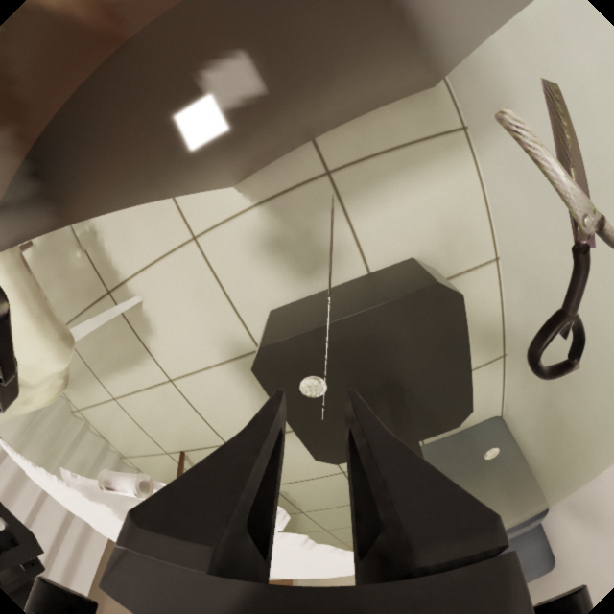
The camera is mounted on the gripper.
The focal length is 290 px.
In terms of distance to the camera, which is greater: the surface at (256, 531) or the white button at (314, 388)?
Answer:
Farther: the white button at (314, 388)
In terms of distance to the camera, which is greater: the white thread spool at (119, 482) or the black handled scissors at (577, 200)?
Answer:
Farther: the white thread spool
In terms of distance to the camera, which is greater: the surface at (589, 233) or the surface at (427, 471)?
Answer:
Farther: the surface at (589, 233)
